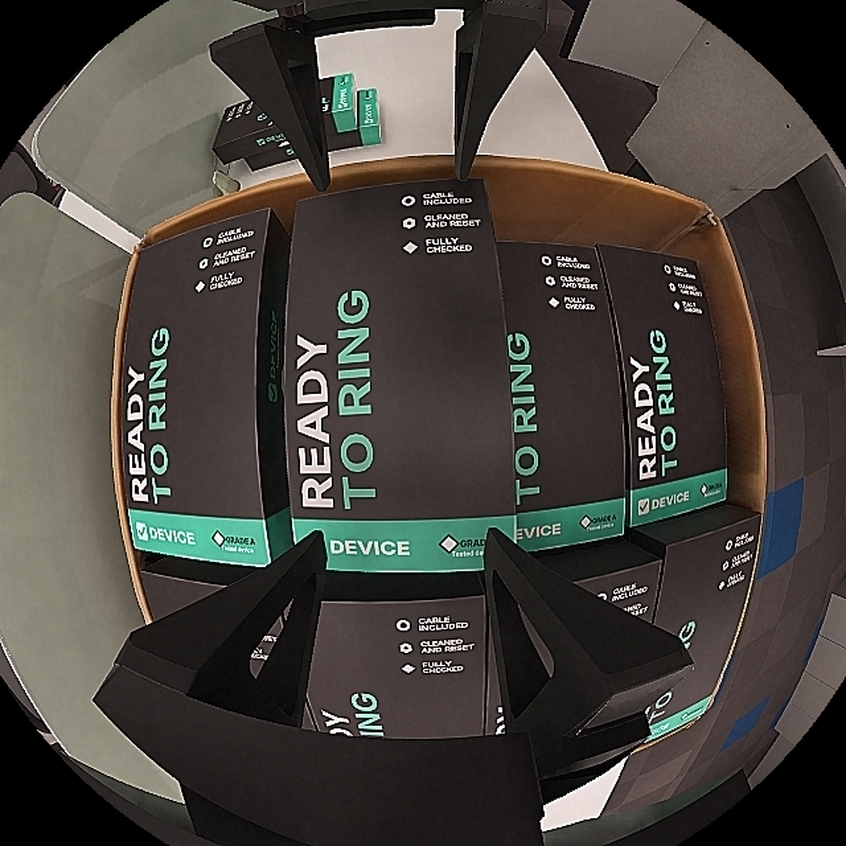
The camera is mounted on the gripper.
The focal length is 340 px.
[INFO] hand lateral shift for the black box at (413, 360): 0.003 m right
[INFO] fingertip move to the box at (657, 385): 0.168 m right; 0.030 m up; 0.097 m forward
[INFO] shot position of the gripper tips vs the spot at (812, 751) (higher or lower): higher
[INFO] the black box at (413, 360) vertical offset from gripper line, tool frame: 0.050 m up
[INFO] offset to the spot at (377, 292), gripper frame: 0.013 m left; 0.079 m up; 0.074 m forward
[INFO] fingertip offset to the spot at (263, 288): 0.076 m left; 0.086 m up; 0.086 m forward
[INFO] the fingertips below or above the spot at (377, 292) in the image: below
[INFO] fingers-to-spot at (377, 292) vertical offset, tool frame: 0.079 m up
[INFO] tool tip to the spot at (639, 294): 0.221 m
